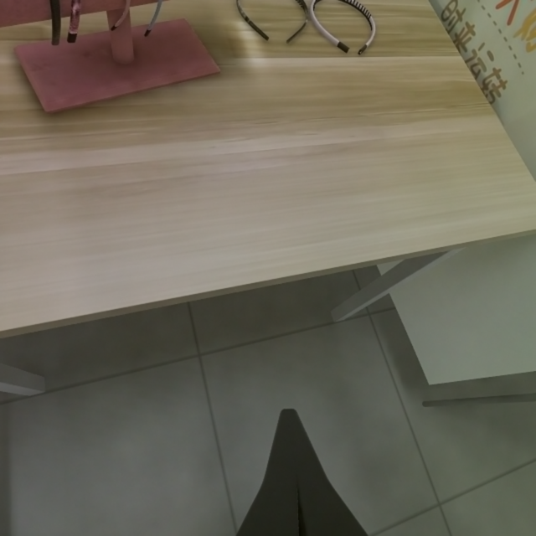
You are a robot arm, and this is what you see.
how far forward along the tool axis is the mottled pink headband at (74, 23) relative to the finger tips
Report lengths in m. About 0.360 m.
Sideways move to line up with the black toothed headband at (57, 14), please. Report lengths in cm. 20.7 cm to the left.
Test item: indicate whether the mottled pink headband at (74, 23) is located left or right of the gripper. That's left.
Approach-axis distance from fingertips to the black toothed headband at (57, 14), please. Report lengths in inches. 13.4 in.
